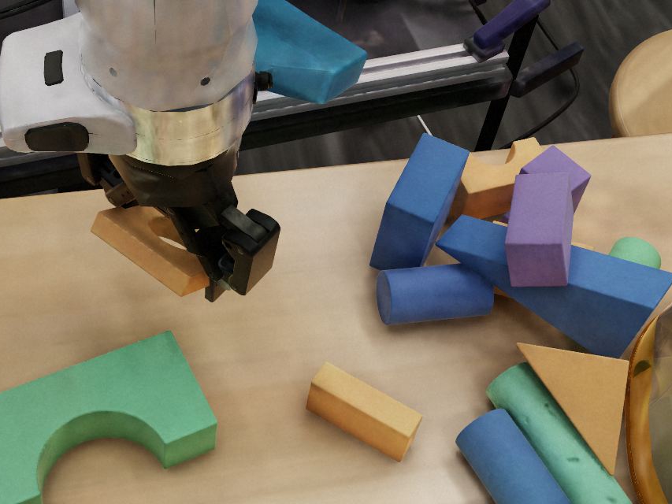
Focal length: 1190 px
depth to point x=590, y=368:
766mm
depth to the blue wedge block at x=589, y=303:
779mm
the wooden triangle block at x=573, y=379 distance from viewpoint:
768mm
